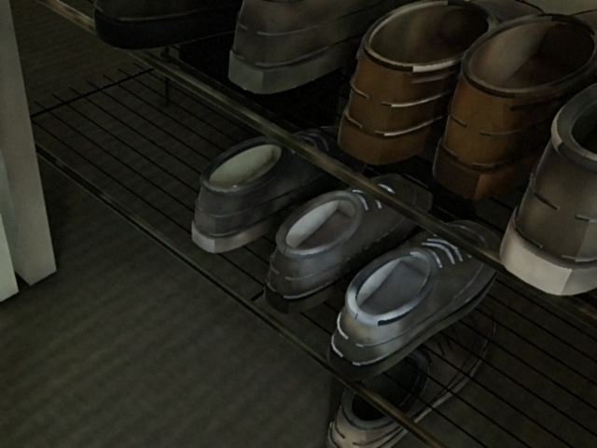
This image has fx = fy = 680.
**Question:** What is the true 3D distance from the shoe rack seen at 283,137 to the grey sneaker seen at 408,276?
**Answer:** It comes to 24cm.

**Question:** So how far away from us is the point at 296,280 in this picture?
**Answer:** The camera is 65cm from the point at 296,280.

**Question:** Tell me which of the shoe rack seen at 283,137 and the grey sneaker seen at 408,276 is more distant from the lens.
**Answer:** I think the grey sneaker.

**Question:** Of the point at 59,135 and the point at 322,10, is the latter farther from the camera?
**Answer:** Nope.

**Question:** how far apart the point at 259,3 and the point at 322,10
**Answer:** I'd say 5cm.

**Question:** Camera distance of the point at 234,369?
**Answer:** The point at 234,369 sits about 75cm away.

